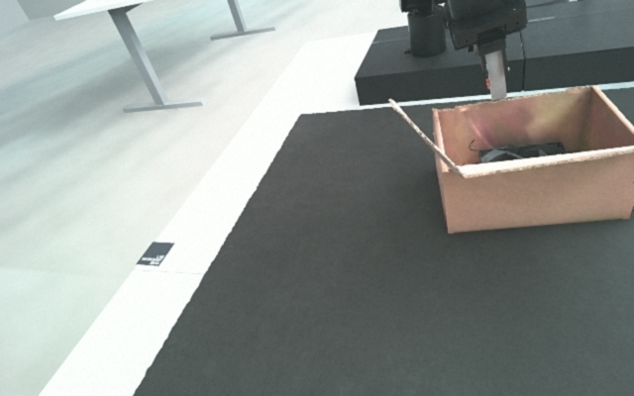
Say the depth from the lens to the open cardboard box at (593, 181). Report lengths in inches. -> Close to 15.7 inches.
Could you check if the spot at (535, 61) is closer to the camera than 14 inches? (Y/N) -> N.
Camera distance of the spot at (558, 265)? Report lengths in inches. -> Roughly 15.7 inches.
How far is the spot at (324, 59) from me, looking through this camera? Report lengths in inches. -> Approximately 39.0 inches.
